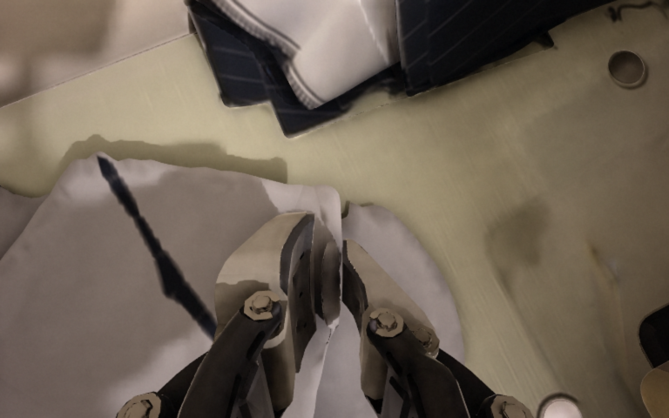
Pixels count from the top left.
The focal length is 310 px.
**Question:** Am I right that point x=42, y=295 is closer to the camera than point x=118, y=100, or not?
**Answer:** yes

**Question:** Does point x=43, y=219 appear deeper in the image than point x=559, y=91?
**Answer:** no

**Question:** From where this photo was taken, how far away is point x=185, y=274? Spell it out.
**Answer:** one hundred forty-five millimetres

**Question:** what depth is point x=375, y=273 at
Spell it out.
**Answer:** one hundred three millimetres

**Question:** Please give distance of point x=480, y=281 from point x=118, y=100. Spell it out.
**Answer:** two hundred thirty-three millimetres

**Question:** Find the depth of point x=480, y=281. Spell it out.
**Answer:** one hundred seventy-one millimetres

**Question:** Measure point x=375, y=273 to point x=559, y=91, straight line. Spell it out.
**Answer:** one hundred seventy-five millimetres

